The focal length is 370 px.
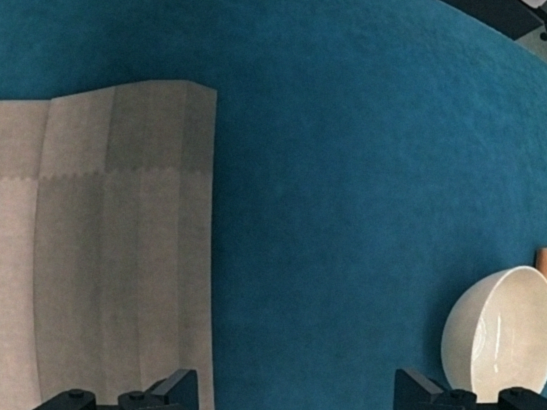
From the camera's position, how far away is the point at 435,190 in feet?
0.920

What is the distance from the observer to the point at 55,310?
17.2cm

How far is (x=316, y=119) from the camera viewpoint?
254 millimetres

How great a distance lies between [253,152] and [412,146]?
131 mm

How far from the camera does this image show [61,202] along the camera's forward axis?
0.181 metres

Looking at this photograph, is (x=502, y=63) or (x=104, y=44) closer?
(x=104, y=44)

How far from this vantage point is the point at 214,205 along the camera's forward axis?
8.73 inches

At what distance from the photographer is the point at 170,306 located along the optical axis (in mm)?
169

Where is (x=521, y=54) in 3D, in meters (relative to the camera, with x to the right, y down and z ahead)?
(0.310, -0.197, 0.373)

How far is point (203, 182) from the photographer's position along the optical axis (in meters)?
0.189

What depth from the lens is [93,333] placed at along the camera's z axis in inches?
6.57

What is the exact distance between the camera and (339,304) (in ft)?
0.779

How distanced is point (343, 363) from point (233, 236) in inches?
4.45

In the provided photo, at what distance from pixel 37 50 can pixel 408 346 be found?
1.097 ft

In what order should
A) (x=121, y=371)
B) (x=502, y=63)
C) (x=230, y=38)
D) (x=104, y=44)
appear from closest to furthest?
1. (x=121, y=371)
2. (x=104, y=44)
3. (x=230, y=38)
4. (x=502, y=63)

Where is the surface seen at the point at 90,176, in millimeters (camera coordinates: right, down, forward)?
(-97, -16, 181)

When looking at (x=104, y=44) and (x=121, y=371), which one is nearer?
(x=121, y=371)

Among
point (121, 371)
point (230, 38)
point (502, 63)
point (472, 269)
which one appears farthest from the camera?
point (502, 63)

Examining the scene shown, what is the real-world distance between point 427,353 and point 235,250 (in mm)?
170

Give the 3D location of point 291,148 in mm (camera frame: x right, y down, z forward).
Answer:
(12, -37, 244)

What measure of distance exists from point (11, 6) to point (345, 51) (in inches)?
10.09

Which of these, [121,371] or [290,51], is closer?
[121,371]

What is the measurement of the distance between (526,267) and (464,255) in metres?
0.063
